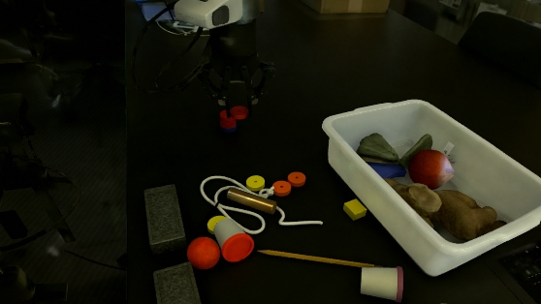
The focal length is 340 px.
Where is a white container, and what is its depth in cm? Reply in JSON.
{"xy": [373, 283], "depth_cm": 46.7}
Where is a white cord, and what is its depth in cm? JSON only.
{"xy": [268, 191], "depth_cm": 61.9}
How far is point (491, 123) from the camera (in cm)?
92.0
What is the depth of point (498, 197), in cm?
63.1
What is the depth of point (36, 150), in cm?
179.3
